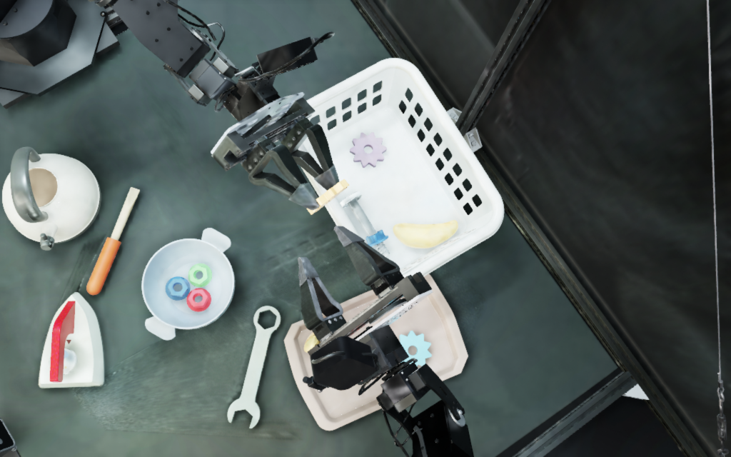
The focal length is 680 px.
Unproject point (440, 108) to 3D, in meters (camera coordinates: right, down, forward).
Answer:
(0.100, -0.159, 0.898)

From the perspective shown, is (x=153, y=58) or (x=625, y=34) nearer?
(x=625, y=34)

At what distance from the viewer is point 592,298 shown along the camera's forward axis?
3.200ft

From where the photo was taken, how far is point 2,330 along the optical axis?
91.4 centimetres

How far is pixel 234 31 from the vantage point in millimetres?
1026

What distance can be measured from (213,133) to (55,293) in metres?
0.311

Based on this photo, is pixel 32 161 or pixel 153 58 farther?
pixel 153 58

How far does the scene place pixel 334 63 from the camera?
102.6 centimetres

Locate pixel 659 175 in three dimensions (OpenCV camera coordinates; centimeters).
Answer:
(28.6, -5.2, 66.0)

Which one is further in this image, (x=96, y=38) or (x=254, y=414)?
(x=96, y=38)

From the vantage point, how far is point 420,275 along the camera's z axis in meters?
0.700

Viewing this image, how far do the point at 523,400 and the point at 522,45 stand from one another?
488 mm

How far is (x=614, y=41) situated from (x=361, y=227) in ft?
1.517

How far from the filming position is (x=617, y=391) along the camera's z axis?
935mm

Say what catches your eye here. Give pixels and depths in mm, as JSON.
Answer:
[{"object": "purple gear", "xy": [372, 138], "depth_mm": 990}, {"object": "yellow toy", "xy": [405, 236], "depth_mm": 947}, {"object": "toy iron", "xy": [72, 364], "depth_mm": 877}, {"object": "pale green toy", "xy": [248, 386], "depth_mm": 910}, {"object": "grey bowl", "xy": [220, 290], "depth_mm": 941}, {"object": "orange gear", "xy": [326, 199], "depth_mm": 732}]

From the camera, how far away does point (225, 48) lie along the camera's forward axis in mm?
1019

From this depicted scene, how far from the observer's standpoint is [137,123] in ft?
3.234

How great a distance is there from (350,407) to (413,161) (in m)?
0.362
